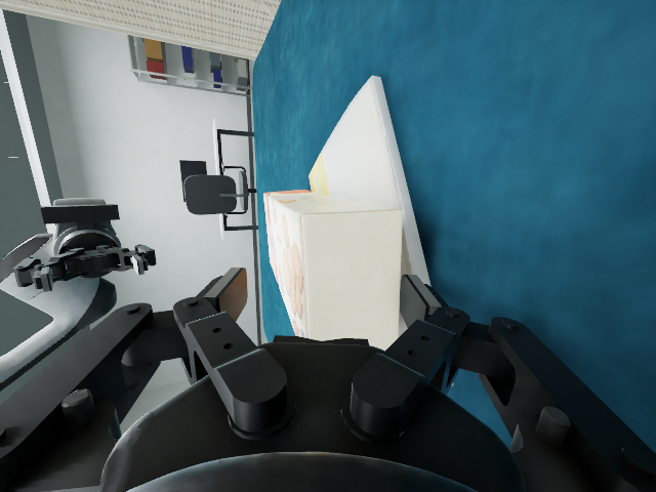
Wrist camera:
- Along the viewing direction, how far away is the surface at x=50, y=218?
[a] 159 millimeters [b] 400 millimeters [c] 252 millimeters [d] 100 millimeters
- b
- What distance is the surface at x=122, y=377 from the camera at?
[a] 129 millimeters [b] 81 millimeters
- b
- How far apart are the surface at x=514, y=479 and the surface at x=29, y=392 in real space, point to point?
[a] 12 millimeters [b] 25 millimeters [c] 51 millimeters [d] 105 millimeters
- d
